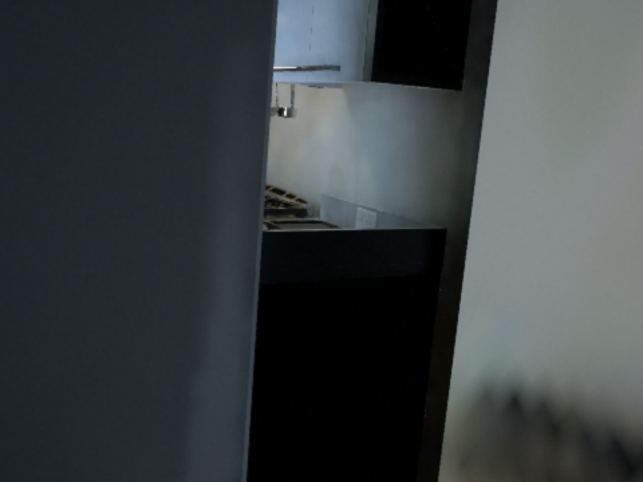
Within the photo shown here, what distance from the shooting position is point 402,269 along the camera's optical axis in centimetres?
201.5

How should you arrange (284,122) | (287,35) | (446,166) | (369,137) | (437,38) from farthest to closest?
(284,122) → (369,137) → (287,35) → (446,166) → (437,38)

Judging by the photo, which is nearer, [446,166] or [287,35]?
[446,166]

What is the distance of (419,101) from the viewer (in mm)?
2165

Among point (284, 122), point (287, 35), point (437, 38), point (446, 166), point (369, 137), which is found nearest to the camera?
point (437, 38)

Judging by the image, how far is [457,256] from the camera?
203.3cm

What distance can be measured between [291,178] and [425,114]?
0.915 m

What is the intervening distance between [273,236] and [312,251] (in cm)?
12.8

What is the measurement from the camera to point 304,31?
6.982 ft

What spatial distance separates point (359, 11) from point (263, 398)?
1.090 metres

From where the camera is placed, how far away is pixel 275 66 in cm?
230.9

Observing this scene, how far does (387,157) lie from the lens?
2.321 meters

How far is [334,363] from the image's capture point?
6.449ft

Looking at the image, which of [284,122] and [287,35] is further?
[284,122]

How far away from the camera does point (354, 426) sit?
6.731ft

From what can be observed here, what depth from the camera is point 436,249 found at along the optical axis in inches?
81.13

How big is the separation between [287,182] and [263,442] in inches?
52.72

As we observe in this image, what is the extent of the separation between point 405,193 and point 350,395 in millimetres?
679

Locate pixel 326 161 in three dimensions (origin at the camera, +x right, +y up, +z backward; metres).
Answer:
(0.018, 0.312, -2.673)

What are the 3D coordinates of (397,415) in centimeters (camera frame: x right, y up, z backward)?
(23.5, -54.3, -212.9)

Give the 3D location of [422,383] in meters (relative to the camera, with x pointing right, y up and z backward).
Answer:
(0.318, -0.448, -2.155)

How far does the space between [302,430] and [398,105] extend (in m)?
1.083
